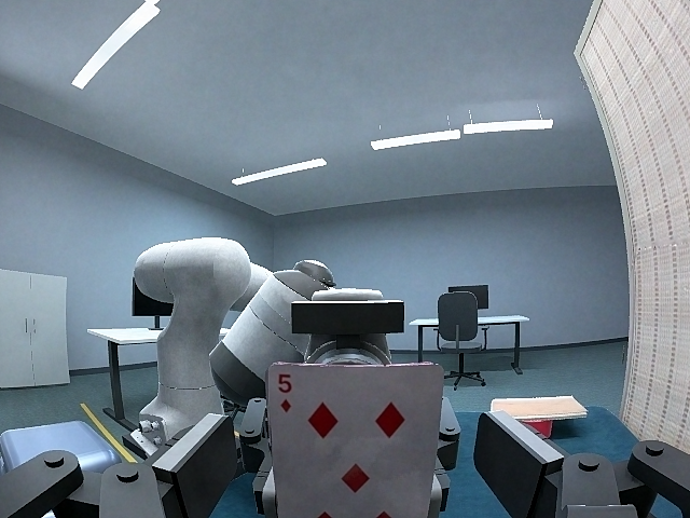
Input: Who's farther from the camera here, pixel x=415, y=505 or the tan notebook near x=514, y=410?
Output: The tan notebook near x=514, y=410.
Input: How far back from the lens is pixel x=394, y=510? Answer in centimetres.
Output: About 8.7 centimetres.
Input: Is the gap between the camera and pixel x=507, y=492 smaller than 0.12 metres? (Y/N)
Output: Y.
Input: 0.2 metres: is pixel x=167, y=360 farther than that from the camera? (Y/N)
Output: Y.
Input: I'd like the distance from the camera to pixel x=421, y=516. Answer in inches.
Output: About 3.4 inches.
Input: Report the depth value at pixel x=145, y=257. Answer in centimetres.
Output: About 46.6 centimetres.
